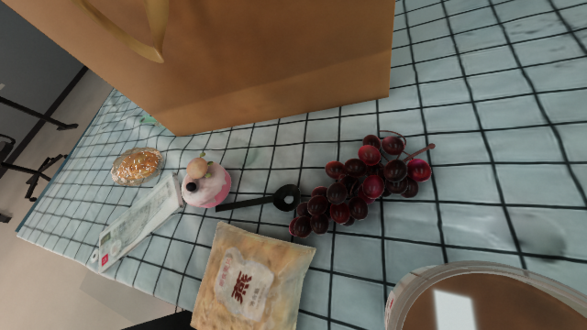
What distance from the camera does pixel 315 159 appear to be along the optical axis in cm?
24.6

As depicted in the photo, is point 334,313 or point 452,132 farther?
point 452,132

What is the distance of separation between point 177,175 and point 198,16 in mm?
257

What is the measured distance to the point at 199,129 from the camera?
35.9 centimetres

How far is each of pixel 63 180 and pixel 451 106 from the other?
0.870m

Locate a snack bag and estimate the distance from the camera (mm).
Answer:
[243,269], 192 mm

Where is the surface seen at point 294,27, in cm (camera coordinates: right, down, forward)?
(0.1, -13.9, 18.6)

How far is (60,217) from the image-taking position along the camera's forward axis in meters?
0.431

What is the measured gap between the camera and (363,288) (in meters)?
0.171

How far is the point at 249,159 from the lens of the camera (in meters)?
0.290

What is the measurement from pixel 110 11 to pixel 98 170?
0.434m

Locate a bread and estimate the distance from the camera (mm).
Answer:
(147,165), 333 mm

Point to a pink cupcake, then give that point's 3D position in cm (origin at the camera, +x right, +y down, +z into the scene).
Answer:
(203,192), at (-11.8, 3.5, 24.1)

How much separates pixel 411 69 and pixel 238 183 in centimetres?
29.2

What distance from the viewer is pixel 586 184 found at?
5.81 inches

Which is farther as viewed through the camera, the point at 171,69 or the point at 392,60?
the point at 392,60

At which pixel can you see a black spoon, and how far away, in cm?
(285,191), 23.9 cm

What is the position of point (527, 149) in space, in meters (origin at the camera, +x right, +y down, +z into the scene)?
(0.215, -0.014, 0.169)

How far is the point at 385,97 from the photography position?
246 mm

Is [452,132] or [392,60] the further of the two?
[392,60]

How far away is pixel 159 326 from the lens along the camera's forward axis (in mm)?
425
